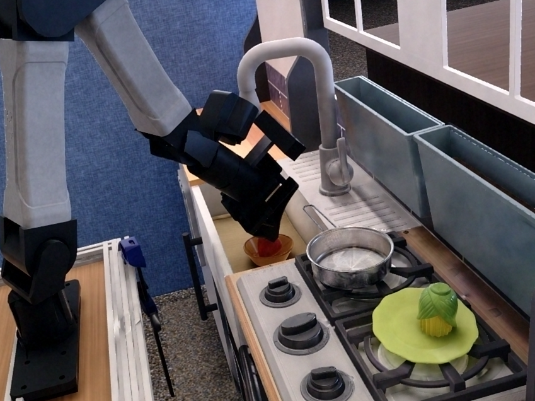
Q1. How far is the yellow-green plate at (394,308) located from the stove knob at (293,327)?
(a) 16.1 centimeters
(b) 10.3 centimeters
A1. (b)

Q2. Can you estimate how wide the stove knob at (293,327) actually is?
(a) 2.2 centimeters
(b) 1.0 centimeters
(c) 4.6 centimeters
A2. (c)

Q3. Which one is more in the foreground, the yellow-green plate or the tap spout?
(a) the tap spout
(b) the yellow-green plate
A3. (b)

